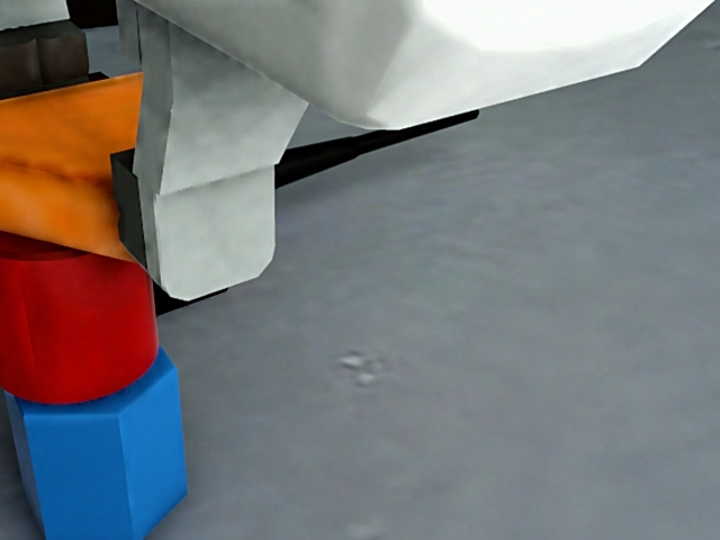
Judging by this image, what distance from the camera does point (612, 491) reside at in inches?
8.15

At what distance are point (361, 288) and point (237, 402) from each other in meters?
0.058

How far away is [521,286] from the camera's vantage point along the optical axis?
274mm

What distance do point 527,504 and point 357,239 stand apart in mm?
113

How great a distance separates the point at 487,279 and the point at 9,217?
0.149m

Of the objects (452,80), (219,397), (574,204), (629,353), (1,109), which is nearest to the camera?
(452,80)

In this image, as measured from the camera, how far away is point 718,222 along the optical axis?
0.310 meters

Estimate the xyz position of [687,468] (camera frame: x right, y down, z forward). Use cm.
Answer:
(7.0, 4.2, 21.4)

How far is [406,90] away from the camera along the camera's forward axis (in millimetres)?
67

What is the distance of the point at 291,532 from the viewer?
19.4 centimetres

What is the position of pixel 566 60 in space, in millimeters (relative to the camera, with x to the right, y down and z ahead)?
(15, -15, 71)

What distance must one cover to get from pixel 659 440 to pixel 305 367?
0.272 feet

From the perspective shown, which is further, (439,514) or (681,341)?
(681,341)

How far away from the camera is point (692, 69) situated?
0.428 meters

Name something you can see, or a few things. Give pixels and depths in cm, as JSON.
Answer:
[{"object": "red cylinder", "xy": [91, 311], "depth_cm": 16.5}, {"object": "blue block", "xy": [118, 446], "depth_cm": 17.5}]

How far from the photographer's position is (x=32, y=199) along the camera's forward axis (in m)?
0.156

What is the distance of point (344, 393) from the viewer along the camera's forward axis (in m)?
0.232

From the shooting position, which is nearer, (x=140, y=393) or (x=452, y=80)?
(x=452, y=80)
